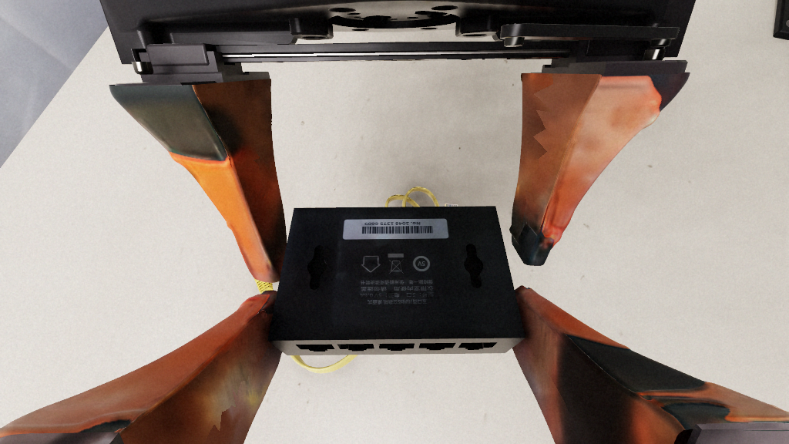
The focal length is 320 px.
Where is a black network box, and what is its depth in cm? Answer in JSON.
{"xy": [439, 302], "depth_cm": 11.0}
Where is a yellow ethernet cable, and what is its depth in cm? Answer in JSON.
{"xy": [331, 367], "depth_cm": 20.1}
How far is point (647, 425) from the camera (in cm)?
5.7
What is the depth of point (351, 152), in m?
0.291
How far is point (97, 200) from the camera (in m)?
0.301
